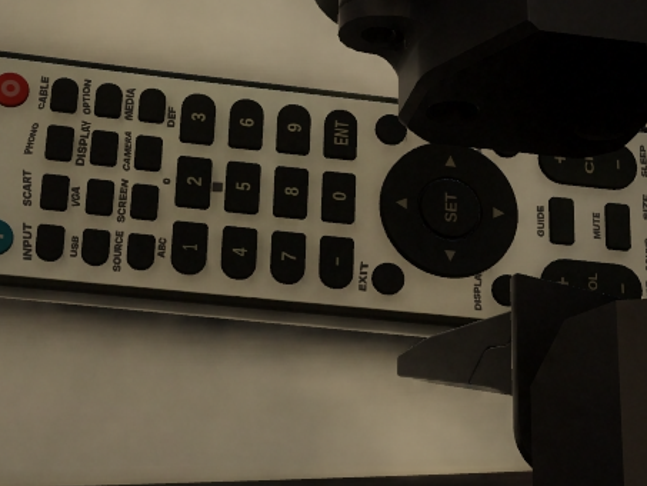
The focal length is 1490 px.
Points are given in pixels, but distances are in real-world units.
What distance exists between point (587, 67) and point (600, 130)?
19 millimetres

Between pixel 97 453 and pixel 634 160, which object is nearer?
pixel 97 453

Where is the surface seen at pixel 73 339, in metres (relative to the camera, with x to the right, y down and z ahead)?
(-0.051, 0.020, 0.302)

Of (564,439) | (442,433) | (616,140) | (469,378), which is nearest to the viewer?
(616,140)

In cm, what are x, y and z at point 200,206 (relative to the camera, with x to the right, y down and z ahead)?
(-2.4, -0.7, 29.5)

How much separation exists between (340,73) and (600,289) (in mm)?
77

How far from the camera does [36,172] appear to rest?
29.2 cm

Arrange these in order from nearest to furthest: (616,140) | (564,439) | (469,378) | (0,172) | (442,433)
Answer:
(616,140) → (564,439) → (469,378) → (0,172) → (442,433)

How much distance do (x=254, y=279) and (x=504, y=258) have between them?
0.053m

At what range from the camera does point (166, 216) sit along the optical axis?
295mm

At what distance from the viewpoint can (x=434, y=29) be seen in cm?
16.5

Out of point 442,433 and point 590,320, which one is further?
point 442,433

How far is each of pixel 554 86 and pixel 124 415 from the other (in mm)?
159

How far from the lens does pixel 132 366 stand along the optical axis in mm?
303

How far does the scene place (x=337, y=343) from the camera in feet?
1.032

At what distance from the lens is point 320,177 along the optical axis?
0.304m

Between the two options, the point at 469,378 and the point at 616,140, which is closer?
the point at 616,140

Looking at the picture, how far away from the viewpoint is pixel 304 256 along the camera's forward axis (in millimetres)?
297

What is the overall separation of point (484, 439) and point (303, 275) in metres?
0.055

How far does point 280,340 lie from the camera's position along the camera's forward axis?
0.312m

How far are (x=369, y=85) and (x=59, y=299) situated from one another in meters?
0.090

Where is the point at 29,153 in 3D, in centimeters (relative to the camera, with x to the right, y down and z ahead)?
(-5.8, -1.8, 29.3)

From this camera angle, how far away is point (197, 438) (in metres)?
0.301
